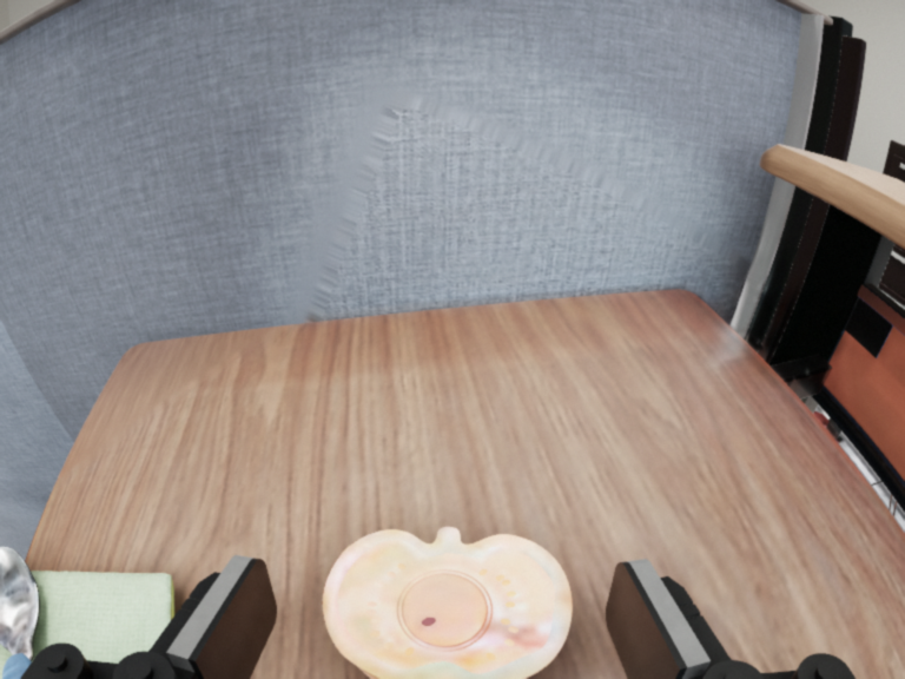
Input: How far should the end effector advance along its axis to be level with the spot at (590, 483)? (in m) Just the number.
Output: 0.060
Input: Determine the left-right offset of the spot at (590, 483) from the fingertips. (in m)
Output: 0.057 right
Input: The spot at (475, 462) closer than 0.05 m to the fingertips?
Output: no
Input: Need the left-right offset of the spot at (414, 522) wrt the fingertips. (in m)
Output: 0.010 left
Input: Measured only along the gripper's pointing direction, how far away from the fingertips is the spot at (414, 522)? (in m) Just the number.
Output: 0.047
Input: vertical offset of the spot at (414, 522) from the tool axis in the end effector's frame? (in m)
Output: 0.012 down
